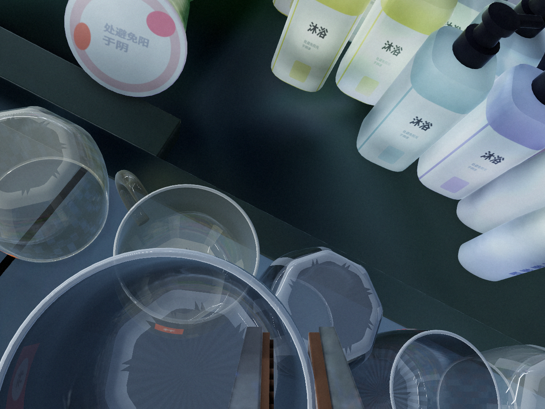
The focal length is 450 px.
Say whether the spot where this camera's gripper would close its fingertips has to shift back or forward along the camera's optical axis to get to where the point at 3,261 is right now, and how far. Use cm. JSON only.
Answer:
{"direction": "forward", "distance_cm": 19.2}

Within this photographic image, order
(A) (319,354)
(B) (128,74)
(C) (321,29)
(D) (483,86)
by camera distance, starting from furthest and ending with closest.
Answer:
(C) (321,29)
(B) (128,74)
(D) (483,86)
(A) (319,354)

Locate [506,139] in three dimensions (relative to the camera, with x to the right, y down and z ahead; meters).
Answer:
(0.194, -0.054, 0.371)

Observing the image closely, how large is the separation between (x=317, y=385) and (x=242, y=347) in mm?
23

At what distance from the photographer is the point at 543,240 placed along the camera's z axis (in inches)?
13.96

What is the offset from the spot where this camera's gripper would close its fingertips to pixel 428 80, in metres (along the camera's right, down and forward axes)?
(0.117, -0.143, 0.224)

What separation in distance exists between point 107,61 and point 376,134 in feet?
0.815

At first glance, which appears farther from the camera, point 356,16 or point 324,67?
point 324,67

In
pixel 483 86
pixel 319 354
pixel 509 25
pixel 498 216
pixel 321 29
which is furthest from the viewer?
pixel 498 216

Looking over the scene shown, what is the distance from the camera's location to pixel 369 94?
0.476m

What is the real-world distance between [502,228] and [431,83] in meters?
0.145

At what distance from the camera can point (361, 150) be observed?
17.99 inches

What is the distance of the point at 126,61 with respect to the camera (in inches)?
14.40

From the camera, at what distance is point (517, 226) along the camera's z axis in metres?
0.372

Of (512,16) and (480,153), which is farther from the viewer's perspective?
(480,153)

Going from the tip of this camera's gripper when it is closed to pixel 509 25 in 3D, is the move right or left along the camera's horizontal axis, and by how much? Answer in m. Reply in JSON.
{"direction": "right", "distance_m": 0.160}

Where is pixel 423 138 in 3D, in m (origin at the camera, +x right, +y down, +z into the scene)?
(0.137, -0.060, 0.406)

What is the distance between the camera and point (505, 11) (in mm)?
317

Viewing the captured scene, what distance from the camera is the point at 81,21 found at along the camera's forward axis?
34.7 cm

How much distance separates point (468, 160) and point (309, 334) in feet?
1.120

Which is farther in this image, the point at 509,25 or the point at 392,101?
the point at 392,101

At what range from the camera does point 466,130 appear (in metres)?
0.397

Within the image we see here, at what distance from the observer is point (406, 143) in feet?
1.372

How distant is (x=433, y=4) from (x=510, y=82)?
3.54 inches

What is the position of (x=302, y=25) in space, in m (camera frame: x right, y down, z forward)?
(0.027, -0.162, 0.403)

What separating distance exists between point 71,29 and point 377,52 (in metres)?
0.269

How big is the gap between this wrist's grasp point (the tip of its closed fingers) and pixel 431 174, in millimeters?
368
